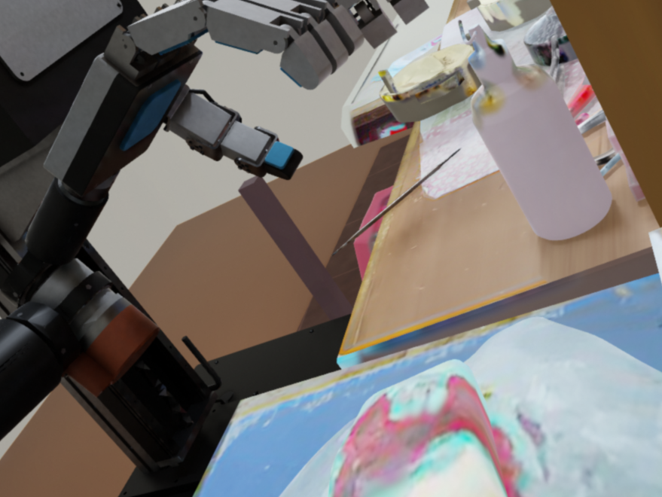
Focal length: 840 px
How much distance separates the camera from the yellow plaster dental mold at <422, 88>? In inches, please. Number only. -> 29.9
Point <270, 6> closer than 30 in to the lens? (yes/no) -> Yes.
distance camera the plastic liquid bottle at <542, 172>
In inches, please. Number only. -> 17.8
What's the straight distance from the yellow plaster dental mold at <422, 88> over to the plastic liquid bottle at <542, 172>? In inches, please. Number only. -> 12.9
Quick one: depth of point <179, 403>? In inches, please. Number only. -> 51.4
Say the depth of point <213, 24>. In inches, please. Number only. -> 21.2
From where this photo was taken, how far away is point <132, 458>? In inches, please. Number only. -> 51.0
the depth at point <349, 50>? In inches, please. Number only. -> 23.1
